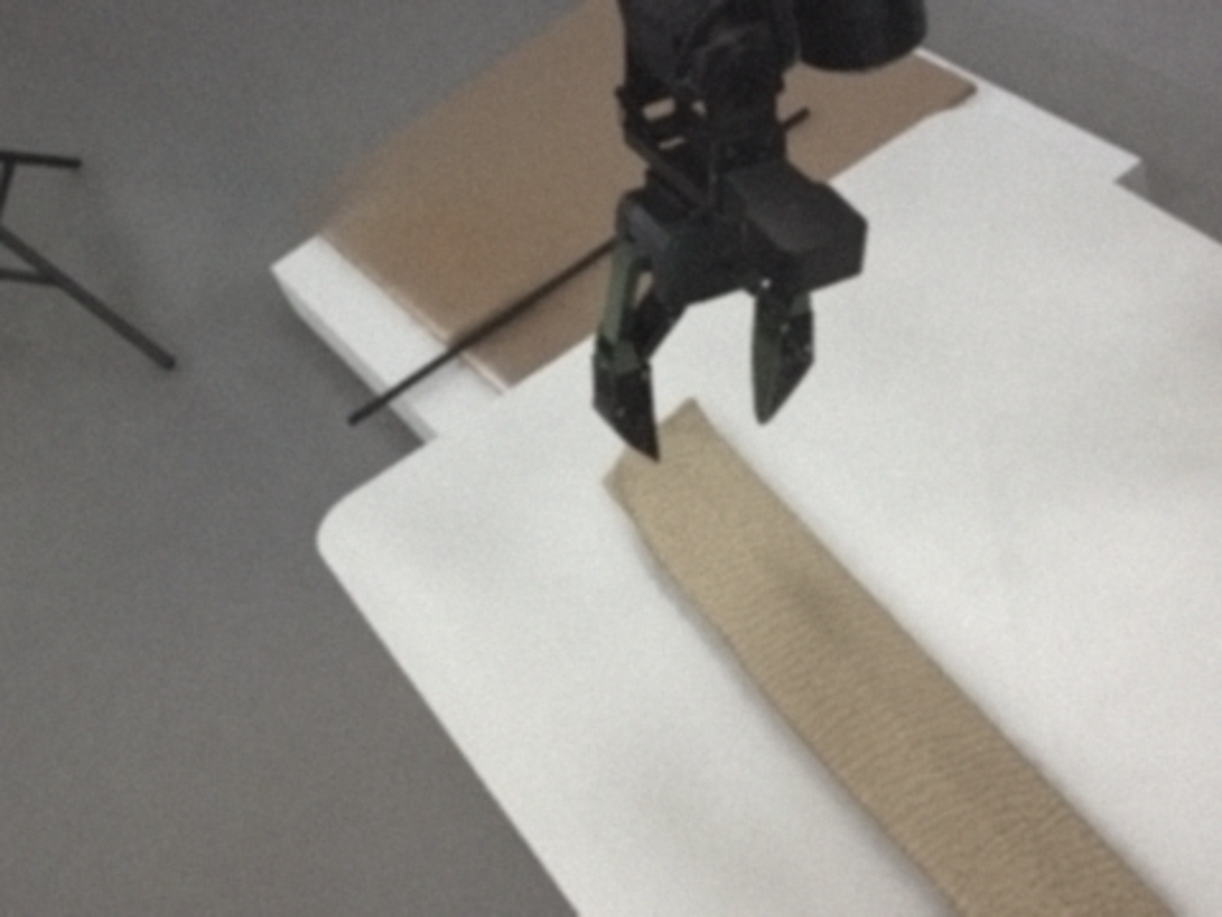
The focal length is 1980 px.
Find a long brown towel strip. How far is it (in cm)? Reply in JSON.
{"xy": [759, 564], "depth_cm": 119.7}
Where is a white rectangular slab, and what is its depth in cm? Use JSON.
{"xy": [372, 350], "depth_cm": 267.5}
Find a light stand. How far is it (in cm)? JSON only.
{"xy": [54, 273], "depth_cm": 296.3}
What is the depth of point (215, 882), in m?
2.264
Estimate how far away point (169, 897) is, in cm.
227.3
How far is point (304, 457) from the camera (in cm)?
272.7
